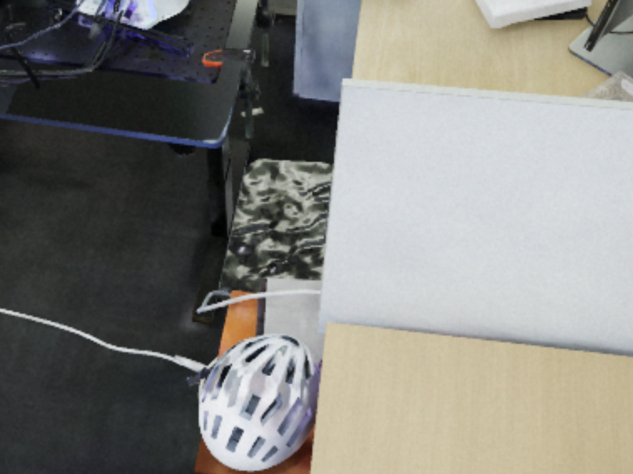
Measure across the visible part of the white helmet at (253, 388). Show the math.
Actual size: about 21.9 cm
Edges: (232, 346), (287, 457)
Size in pixels = sqrt((287 - 232)^2 + (457 - 346)^2) = 124 px
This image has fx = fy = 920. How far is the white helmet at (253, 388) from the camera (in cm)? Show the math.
Distance from the camera = focal length * actual size / size in pixels = 920 * 21.9 / 124 = 162.5 cm
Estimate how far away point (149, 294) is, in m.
2.465
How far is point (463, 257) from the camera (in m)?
1.420
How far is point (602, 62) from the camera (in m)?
1.967
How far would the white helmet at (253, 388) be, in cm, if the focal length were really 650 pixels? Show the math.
Distance from the camera = focal length * actual size / size in pixels = 650 * 21.9 / 124 = 114.8 cm
